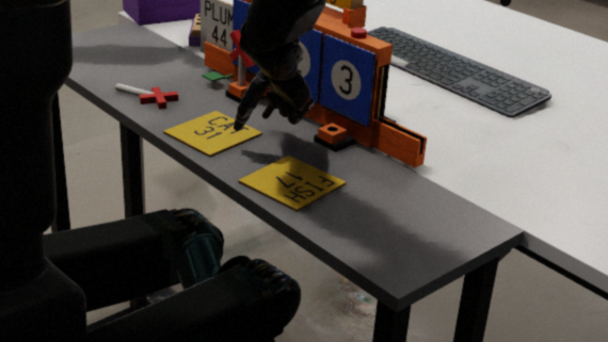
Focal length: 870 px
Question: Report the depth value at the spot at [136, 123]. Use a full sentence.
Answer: As far as I can tell, the spot at [136, 123] is 1.40 m from the camera.

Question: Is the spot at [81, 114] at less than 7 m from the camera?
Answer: Yep.

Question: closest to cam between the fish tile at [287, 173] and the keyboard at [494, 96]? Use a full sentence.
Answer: Of the fish tile at [287, 173] and the keyboard at [494, 96], nearest the camera position is the fish tile.

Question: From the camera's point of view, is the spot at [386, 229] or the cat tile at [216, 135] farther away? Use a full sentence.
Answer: Measured from the camera, the farther of the cat tile at [216, 135] and the spot at [386, 229] is the cat tile at [216, 135].

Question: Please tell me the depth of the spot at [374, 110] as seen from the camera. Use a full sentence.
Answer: The estimated depth of the spot at [374, 110] from the camera is 1.33 m.

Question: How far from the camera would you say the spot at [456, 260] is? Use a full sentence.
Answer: The depth of the spot at [456, 260] is 1.10 m.

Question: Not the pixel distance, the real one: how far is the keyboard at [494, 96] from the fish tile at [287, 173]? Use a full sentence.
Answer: Taking depth into account, the keyboard at [494, 96] and the fish tile at [287, 173] are 0.47 m apart.

